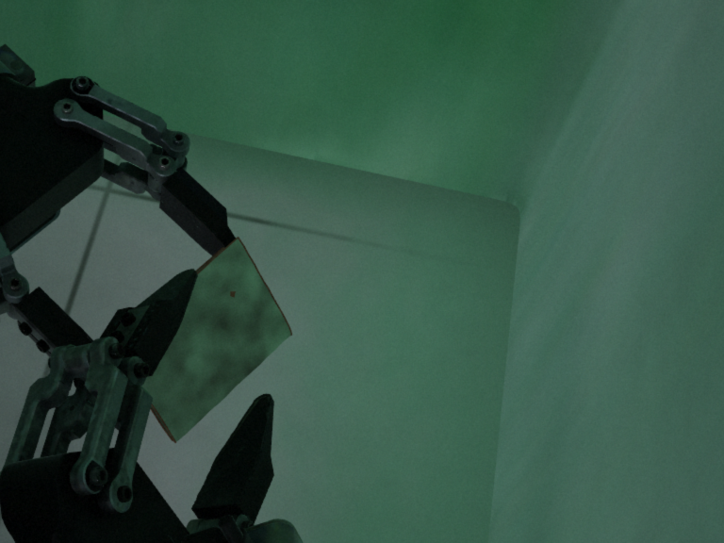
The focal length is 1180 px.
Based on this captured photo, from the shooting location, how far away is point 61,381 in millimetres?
376

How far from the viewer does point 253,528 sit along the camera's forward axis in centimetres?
33.2

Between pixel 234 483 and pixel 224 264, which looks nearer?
pixel 234 483

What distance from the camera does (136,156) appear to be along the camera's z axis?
1.587 ft

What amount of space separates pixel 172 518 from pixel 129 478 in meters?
0.032

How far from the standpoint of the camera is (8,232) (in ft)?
1.540

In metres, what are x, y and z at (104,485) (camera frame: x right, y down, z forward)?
(-0.078, 0.064, 0.354)

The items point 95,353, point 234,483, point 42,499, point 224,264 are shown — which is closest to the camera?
point 42,499

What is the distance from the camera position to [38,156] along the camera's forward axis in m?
0.476

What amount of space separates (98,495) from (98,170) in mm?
184

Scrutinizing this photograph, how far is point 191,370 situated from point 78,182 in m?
0.096

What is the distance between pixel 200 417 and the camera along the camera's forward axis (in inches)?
18.40

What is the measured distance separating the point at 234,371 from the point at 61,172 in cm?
10.7

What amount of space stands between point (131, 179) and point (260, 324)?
0.285 ft

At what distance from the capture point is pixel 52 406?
1.237 ft

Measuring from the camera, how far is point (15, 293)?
45.1 cm

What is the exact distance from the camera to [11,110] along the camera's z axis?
0.482 metres

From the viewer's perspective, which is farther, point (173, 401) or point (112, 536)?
point (173, 401)

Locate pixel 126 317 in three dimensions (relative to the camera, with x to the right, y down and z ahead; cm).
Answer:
(-8.0, 1.6, 40.2)

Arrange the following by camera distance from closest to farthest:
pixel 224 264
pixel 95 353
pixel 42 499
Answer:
pixel 42 499, pixel 95 353, pixel 224 264

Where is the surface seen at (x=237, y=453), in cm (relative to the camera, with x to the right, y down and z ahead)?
(-4.8, 6.9, 44.9)

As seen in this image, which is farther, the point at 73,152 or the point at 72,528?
the point at 73,152

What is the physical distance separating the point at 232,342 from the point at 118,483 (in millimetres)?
124
